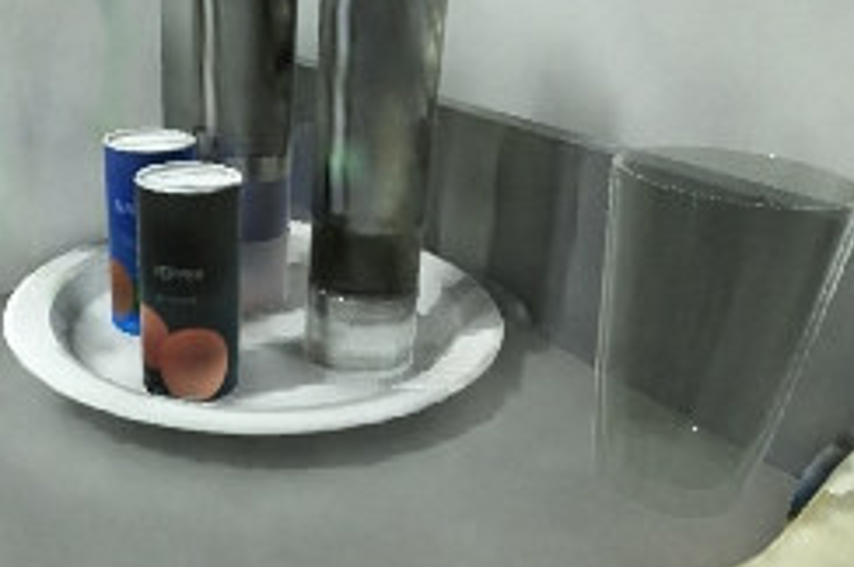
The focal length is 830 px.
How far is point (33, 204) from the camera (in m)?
0.42
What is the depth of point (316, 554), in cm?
26.1
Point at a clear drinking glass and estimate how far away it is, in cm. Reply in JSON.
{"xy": [705, 344], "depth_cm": 25.4}
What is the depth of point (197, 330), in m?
0.32
